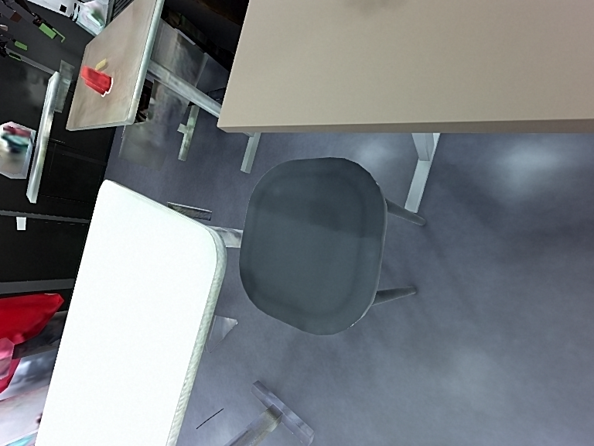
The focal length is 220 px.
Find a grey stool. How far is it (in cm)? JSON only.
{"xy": [313, 289], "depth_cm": 39.5}
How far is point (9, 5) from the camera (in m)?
0.767
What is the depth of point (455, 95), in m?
0.161
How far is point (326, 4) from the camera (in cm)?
24.0
